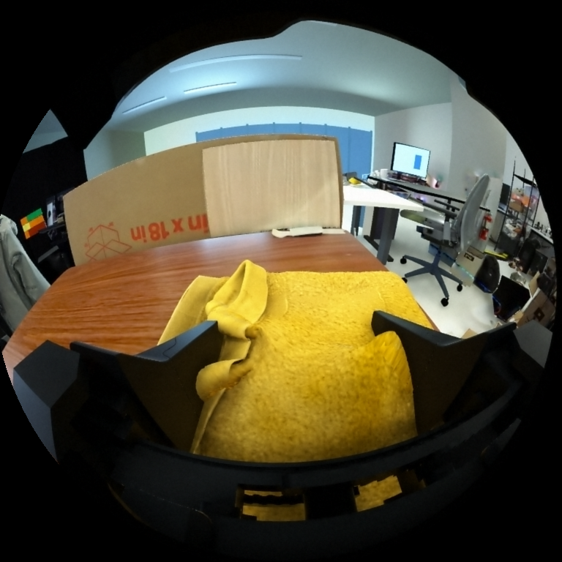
Input: camera to the white tape at [307, 230] distance pls
No need to be exact.
Output: 28 centimetres
Input: What's the camera's distance to the brown cardboard sheet at [96, 214]? No need to be exact.
Output: 26 centimetres
Input: How far does the grey chair at [462, 235] lie from the point of view of this shot? No need to be exact.
Output: 94 centimetres
Input: Next: the surface at [361, 270] or the light wood grain board at [304, 181], which is closer to the camera?
Output: the surface at [361, 270]
Input: In this image, which is closer: the surface at [350, 282] or the surface at [83, 285]?
Output: the surface at [350, 282]
Input: How far is the brown cardboard sheet at [96, 214] away from the white tape at [307, 230]? No need to be exact.
Output: 41 centimetres
